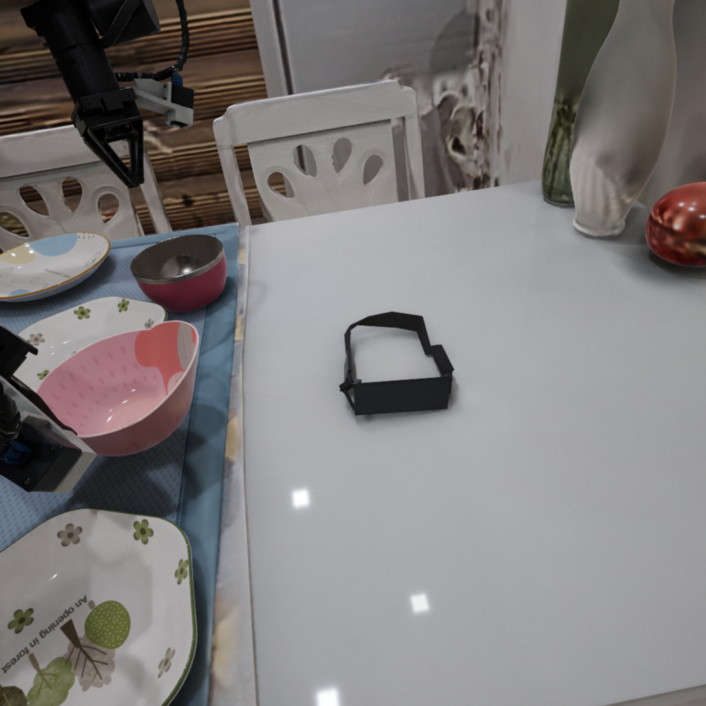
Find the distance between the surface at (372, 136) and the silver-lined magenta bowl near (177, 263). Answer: 0.456m
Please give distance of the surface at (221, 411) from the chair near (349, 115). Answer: 0.638m
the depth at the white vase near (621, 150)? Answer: 0.622m
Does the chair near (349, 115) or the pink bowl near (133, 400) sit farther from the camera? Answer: the chair
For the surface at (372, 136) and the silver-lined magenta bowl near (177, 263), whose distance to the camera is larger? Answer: the surface at (372, 136)
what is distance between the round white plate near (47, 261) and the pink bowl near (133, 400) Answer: 0.477m
